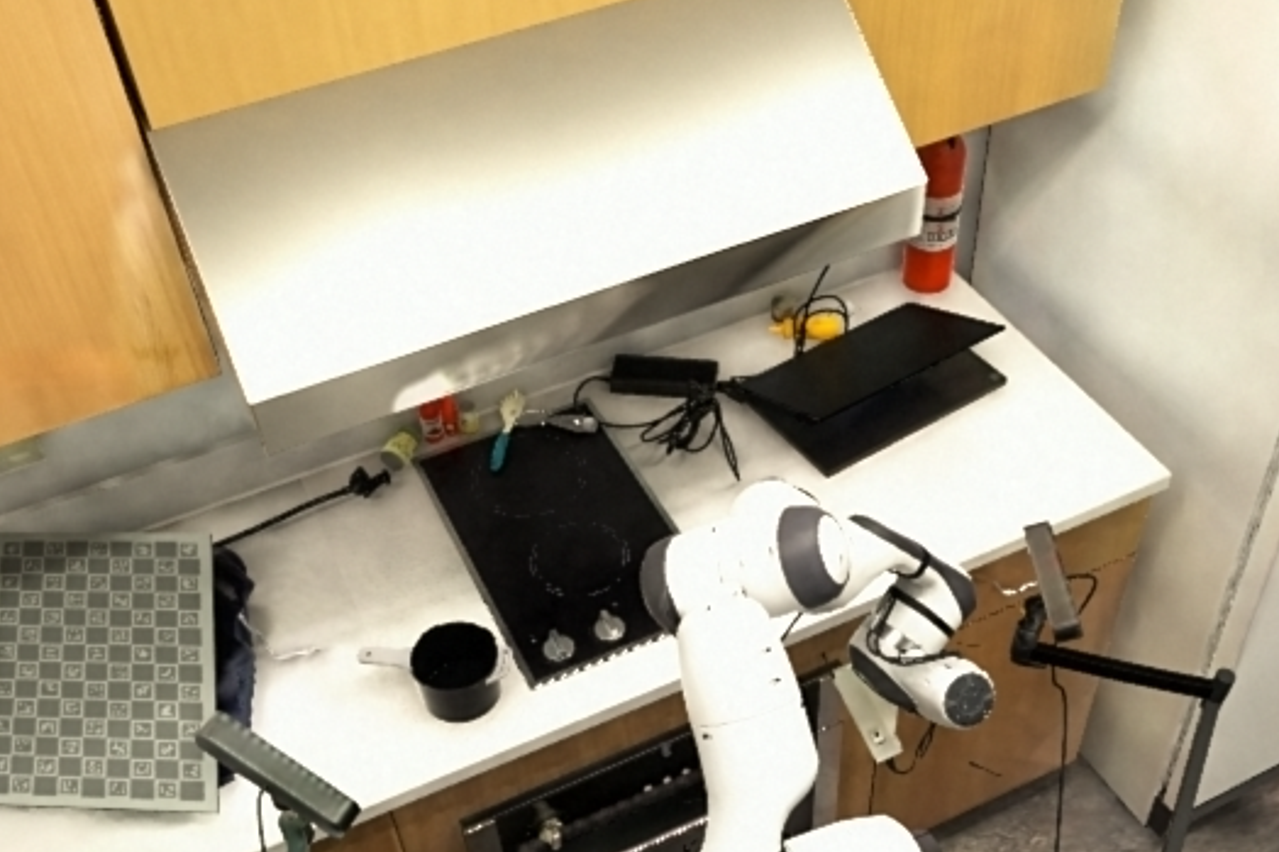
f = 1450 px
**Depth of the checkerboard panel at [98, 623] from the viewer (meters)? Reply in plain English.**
It's about 1.9 m away.

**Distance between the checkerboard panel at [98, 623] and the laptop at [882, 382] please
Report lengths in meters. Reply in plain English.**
roughly 1.2 m

